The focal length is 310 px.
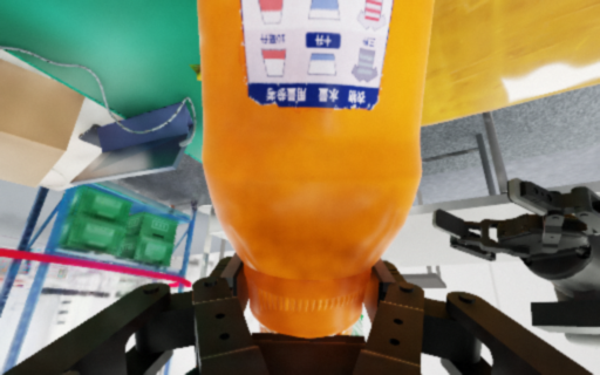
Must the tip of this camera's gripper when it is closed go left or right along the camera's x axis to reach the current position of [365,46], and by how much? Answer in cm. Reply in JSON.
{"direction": "right", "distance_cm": 1.7}

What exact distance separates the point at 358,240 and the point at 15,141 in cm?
60.8

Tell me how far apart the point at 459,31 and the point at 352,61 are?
0.41m

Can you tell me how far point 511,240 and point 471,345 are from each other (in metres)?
0.29

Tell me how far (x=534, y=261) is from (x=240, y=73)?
38.8 centimetres

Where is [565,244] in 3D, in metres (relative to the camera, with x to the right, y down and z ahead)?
(0.261, 0.056, 0.309)

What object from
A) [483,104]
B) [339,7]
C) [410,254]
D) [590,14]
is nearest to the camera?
[339,7]

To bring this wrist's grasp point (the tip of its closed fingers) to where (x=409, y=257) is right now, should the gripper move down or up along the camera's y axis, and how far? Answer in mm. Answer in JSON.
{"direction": "down", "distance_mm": 355}

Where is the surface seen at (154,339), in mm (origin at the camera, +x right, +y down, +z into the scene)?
(-47, 49, 102)

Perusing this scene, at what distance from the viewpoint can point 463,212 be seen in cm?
112.6

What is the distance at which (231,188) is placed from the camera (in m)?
0.10

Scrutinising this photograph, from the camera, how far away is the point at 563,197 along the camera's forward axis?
27.1 cm

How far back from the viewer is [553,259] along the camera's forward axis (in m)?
0.33

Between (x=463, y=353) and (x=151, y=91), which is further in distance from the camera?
(x=151, y=91)

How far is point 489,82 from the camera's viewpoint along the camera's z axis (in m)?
0.50

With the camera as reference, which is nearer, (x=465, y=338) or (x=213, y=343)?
(x=213, y=343)

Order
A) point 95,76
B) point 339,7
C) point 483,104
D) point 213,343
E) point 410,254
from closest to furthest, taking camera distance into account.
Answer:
point 213,343, point 339,7, point 95,76, point 483,104, point 410,254

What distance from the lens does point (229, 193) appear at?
0.329ft

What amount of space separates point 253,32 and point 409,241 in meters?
1.54

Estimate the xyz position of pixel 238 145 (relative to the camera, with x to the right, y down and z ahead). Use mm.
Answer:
(-20, -14, 102)

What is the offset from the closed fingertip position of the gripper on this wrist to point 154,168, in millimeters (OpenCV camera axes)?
(-242, -72, 362)

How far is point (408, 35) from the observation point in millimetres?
102

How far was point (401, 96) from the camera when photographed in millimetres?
107

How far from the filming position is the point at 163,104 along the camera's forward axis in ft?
1.91

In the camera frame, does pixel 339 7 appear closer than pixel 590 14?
Yes

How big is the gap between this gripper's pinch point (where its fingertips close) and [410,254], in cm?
172.3

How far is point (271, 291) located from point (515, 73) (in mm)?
542
